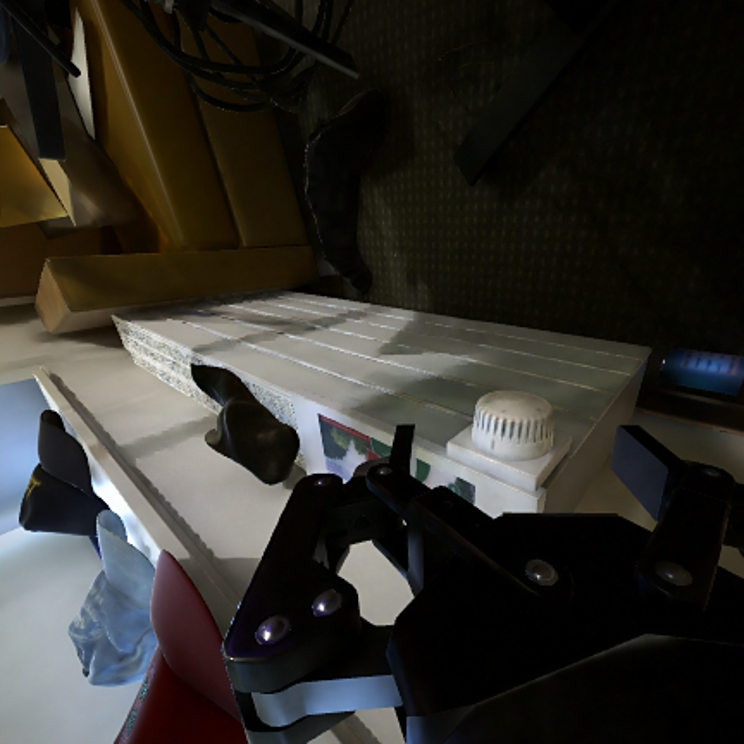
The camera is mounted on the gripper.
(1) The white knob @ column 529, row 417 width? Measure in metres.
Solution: 0.058 metres.
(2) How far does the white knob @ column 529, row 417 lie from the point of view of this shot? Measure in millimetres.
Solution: 262 millimetres.
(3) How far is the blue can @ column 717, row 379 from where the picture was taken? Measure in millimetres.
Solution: 605 millimetres.
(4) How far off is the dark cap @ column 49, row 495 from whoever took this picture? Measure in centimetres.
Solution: 59.7 centimetres.
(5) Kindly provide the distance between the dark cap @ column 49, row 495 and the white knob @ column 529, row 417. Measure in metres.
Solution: 0.788 metres.
